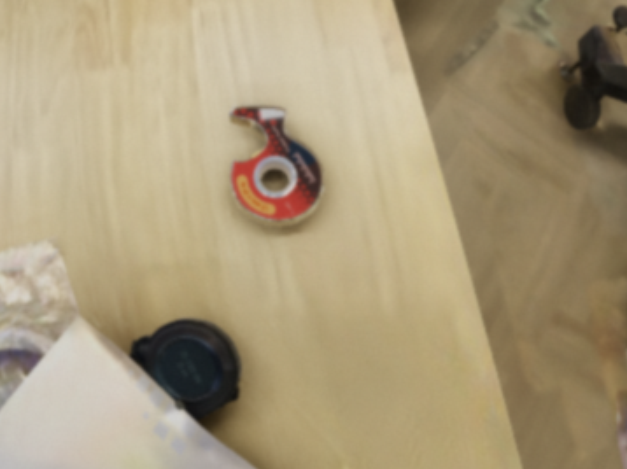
The scene depth at the spot at (410, 303) is 35 cm.
In this image, the depth of the tape dispenser located at (281, 156) is roughly 34 cm.
The range from the camera to the spot at (431, 111) is 112 cm.
Weighing the spot at (335, 48) against the spot at (450, 35) for camera distance, the nearer is the spot at (335, 48).
